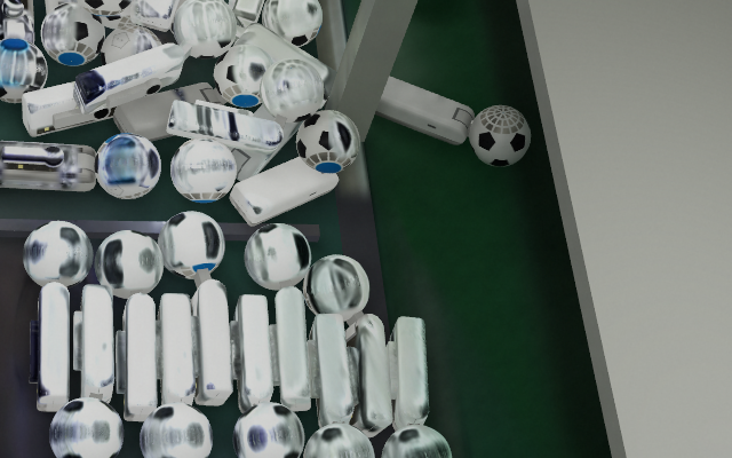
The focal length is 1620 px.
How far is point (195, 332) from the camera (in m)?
1.479
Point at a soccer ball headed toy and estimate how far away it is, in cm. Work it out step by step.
Location: (132, 274)
Edge pixels: (129, 230), (129, 421)
Span in the image = 421 - 230 = 191 px
True span ≈ 17.6 cm
Depth = focal length * true span / span in the image = 1620 * 17.6 / 191 = 149.3 cm
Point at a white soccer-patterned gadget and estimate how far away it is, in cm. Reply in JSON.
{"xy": [447, 120], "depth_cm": 167.3}
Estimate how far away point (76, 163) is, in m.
1.555
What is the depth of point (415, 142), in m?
1.697
